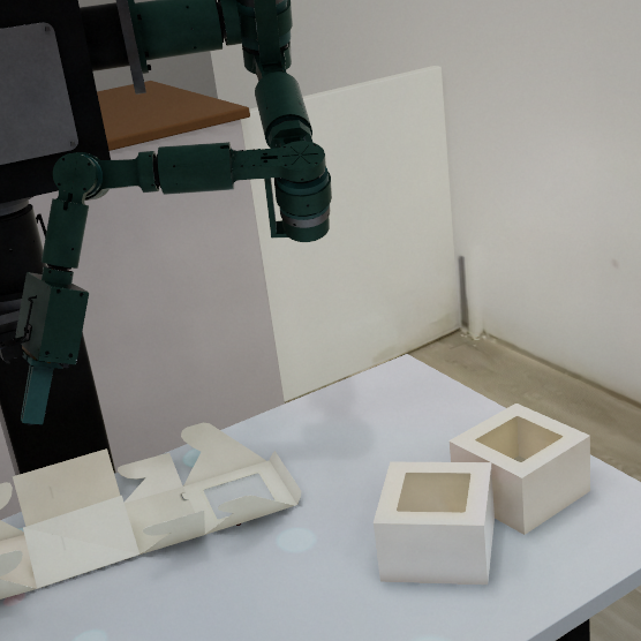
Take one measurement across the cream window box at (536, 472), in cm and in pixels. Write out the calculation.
Physical size ≈ 14.5 cm
Edge pixels: (497, 414), (561, 510)
Size in pixels = √((561 − 497)² + (510 − 414)²) = 115 px
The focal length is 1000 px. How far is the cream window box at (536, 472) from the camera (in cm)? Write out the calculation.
Depth = focal length × physical size / size in pixels = 1000 × 14.5 / 115 = 126.1 cm
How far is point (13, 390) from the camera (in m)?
1.486
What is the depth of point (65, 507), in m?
1.285
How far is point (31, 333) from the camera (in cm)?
120.5
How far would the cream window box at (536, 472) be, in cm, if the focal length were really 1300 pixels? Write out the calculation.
Depth = focal length × physical size / size in pixels = 1300 × 14.5 / 115 = 163.9 cm
